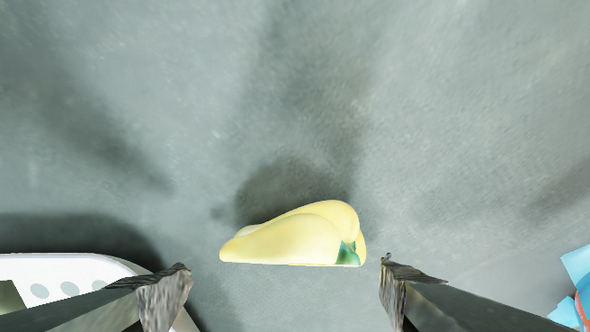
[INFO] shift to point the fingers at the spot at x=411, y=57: Right by 4.2 centimeters and up by 7.4 centimeters
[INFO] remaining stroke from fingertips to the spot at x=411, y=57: 0.9 centimeters
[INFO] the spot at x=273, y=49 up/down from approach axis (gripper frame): Up by 7.6 centimeters
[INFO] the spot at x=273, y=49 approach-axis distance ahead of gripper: 0.9 centimeters
